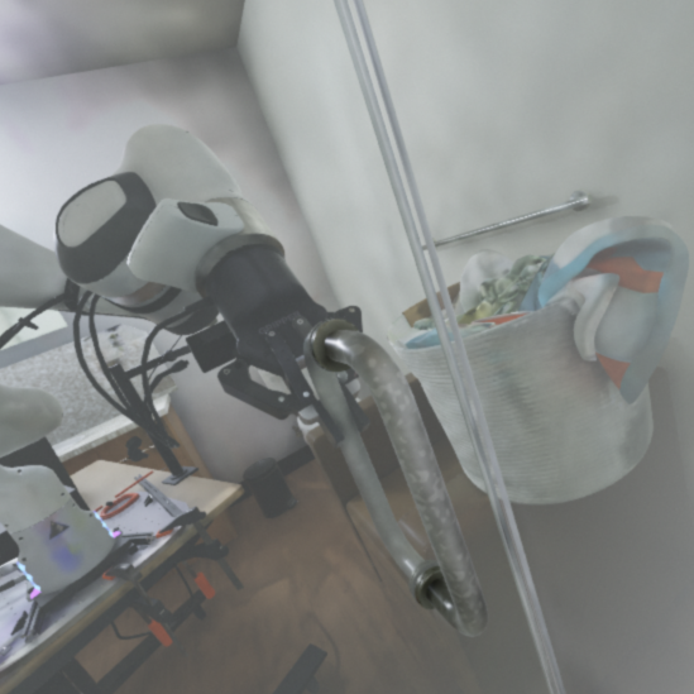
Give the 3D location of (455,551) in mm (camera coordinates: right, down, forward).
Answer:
(61, 116, 200)

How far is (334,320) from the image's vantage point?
0.229 metres

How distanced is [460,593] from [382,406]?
12.7 cm

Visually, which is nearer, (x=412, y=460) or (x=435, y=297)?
(x=412, y=460)

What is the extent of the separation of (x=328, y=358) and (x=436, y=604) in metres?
0.196

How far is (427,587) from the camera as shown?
268 mm

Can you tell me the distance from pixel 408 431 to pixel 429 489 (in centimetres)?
3.6

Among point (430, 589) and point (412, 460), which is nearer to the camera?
point (412, 460)

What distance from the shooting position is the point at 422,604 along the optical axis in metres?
0.268

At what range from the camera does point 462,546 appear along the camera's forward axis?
202 mm

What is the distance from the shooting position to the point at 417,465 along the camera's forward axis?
0.617 feet

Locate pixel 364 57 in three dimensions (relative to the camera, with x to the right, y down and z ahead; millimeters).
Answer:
(11, -160, 229)

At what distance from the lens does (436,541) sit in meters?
0.201

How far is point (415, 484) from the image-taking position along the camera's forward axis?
0.193m

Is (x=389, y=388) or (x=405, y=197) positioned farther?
(x=405, y=197)

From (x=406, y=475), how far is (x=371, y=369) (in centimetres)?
6.1

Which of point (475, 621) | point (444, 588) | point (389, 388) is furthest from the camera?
point (444, 588)

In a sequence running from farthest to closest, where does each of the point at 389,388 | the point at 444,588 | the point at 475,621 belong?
the point at 444,588 → the point at 475,621 → the point at 389,388

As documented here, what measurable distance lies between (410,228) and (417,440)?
0.450 feet

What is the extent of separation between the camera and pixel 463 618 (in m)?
0.215

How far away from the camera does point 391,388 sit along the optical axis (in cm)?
18.1

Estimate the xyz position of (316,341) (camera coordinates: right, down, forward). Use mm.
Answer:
(-17, 0, 225)

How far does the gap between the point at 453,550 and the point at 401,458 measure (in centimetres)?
6.4
